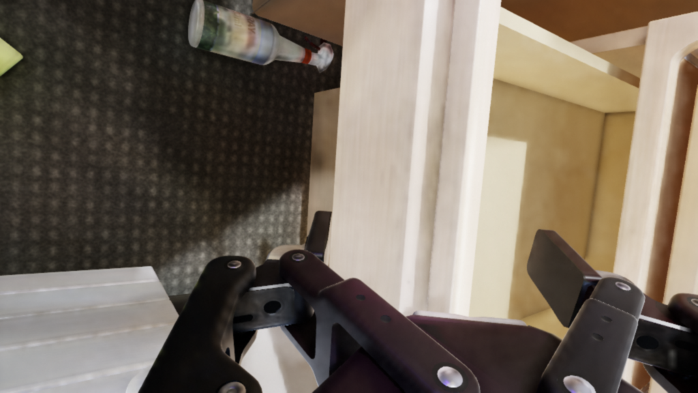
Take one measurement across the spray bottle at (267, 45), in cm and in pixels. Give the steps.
True size ≈ 29.8 cm
Edge pixels: (188, 20), (328, 65)
Apparent size = √((328 - 188)² + (65 - 20)²) = 147 px
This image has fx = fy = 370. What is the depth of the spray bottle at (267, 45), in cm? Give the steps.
Distance = focal length · true size / apparent size = 370 · 29.8 / 147 = 75.0 cm
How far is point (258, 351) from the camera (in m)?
0.602
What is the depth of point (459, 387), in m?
0.068
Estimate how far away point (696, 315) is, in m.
0.100
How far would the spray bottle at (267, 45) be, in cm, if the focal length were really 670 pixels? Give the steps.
Distance = focal length · true size / apparent size = 670 · 29.8 / 147 = 135.8 cm
